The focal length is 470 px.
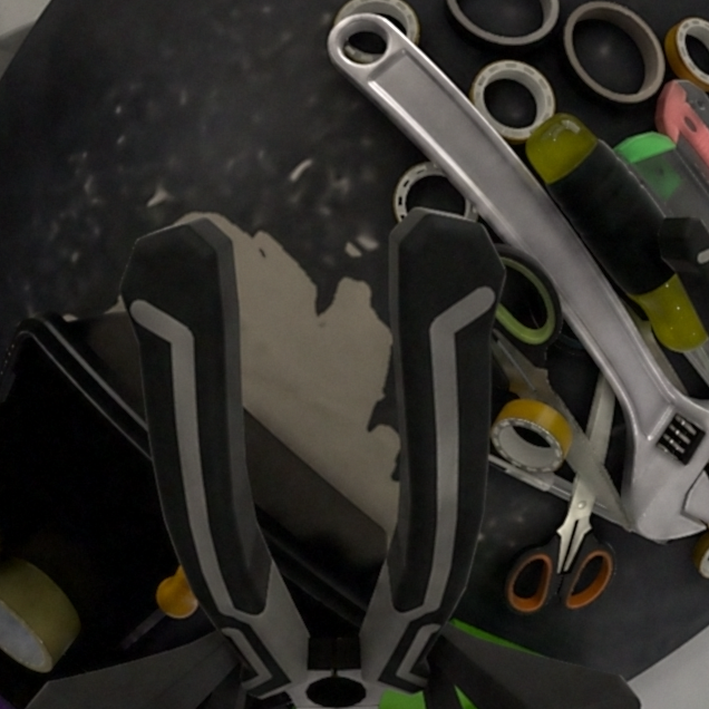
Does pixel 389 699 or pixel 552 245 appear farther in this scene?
pixel 389 699

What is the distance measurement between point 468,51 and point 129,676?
23.5 centimetres

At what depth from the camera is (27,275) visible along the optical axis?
222 mm

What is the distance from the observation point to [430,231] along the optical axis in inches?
2.43

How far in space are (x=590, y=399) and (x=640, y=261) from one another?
0.079 metres

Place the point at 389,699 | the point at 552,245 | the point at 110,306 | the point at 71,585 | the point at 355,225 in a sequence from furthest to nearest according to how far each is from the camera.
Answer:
the point at 71,585
the point at 389,699
the point at 110,306
the point at 355,225
the point at 552,245

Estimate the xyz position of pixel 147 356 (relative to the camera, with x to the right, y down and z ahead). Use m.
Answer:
(-0.031, 0.000, 0.066)

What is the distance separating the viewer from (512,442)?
206mm

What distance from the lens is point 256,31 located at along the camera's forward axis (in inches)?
6.95

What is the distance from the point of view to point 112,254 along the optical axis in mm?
213

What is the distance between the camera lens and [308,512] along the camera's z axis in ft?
0.633

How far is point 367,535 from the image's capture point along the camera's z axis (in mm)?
213

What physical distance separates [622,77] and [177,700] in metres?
0.262

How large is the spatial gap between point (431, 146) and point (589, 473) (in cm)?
15.9

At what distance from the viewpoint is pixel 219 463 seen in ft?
0.238

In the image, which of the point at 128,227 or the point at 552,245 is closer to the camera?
the point at 552,245

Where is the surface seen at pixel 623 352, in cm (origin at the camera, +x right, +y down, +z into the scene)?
(11.5, -0.1, 17.7)
